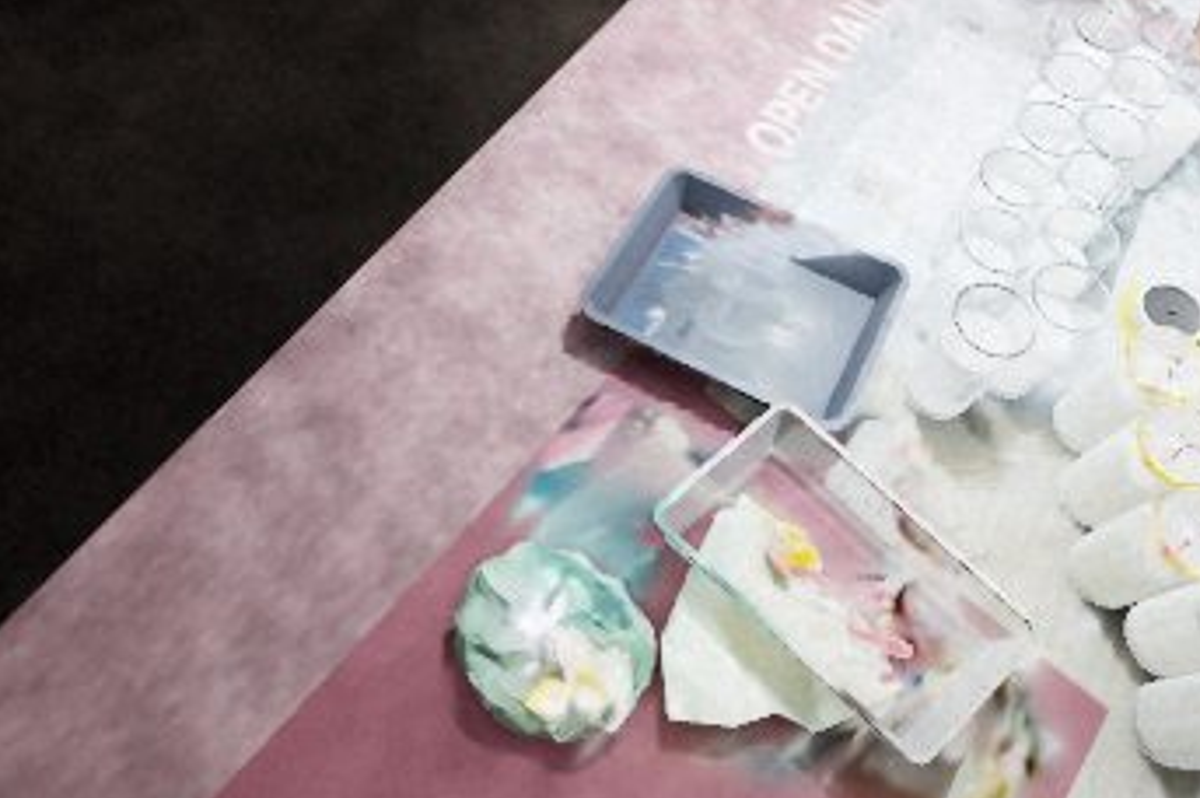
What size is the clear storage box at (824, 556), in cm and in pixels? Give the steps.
Actual size: about 31.5 cm
Opposite edges: (713, 455), (982, 700)
Size in the image = sqrt((982 - 713)^2 + (700 - 455)^2) = 364 px
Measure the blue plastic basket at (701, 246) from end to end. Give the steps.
Actual size: about 30.5 cm
Opposite edges: (619, 238), (877, 353)
Size in the image = sqrt((877 - 619)^2 + (353 - 238)^2) = 282 px
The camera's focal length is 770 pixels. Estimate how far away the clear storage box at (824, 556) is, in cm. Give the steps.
Distance from the camera = focal length * actual size / size in the image = 770 * 31.5 / 364 = 66.6 cm
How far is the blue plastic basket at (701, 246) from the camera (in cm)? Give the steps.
Distance from the camera = focal length * actual size / size in the image = 770 * 30.5 / 282 = 83.3 cm
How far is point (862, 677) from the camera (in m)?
0.707
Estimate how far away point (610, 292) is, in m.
0.837
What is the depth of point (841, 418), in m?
0.770
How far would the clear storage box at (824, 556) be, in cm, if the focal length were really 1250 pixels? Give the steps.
Distance from the camera = focal length * actual size / size in the image = 1250 * 31.5 / 364 = 108.2 cm
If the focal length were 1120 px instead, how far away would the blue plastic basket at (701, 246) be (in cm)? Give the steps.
Distance from the camera = focal length * actual size / size in the image = 1120 * 30.5 / 282 = 121.1 cm
